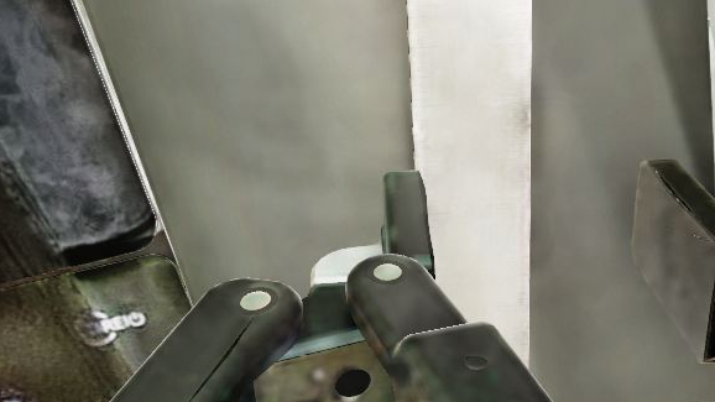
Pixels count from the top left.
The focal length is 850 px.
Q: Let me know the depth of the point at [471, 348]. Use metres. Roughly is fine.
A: Somewhere near 0.09 metres.
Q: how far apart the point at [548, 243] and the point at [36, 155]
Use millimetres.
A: Approximately 120 millimetres.
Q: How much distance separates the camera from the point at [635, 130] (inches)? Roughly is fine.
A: Looks like 7 inches.
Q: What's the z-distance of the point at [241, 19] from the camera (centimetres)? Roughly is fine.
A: 17 centimetres, roughly.
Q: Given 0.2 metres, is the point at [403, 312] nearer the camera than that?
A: Yep
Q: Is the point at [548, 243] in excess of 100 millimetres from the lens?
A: Yep
